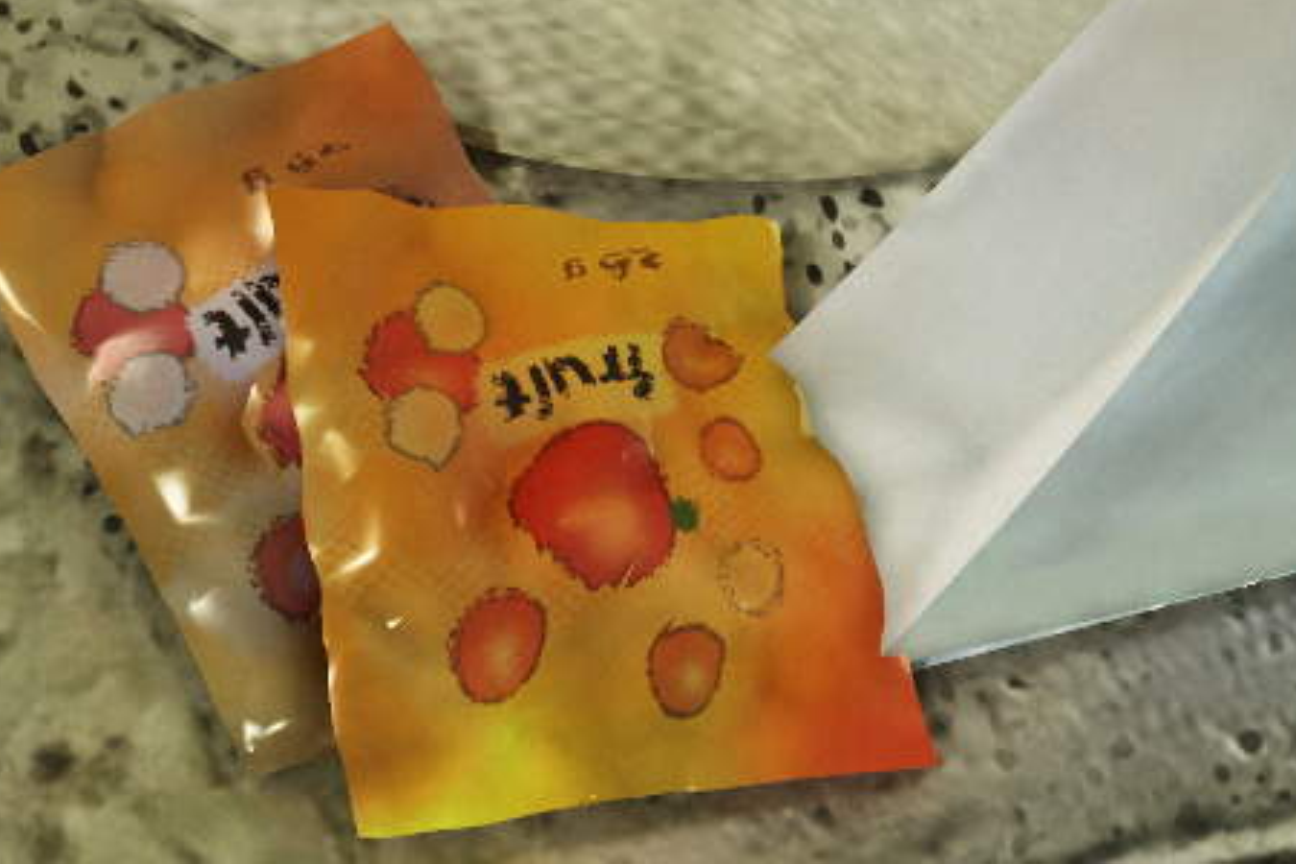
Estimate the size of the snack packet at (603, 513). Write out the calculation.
True size ≈ 10.3 cm
Endpoints: (563, 213), (641, 797)
Apparent size = √((641 − 563)² + (797 − 213)²) = 589 px
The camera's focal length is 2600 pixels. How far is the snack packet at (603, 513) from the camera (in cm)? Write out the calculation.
Distance from the camera = focal length × true size / apparent size = 2600 × 10.3 / 589 = 45.5 cm
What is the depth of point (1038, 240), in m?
0.379
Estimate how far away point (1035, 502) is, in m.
0.379
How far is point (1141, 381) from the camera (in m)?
0.343
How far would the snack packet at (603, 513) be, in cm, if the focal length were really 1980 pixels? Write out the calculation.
Distance from the camera = focal length × true size / apparent size = 1980 × 10.3 / 589 = 34.6 cm
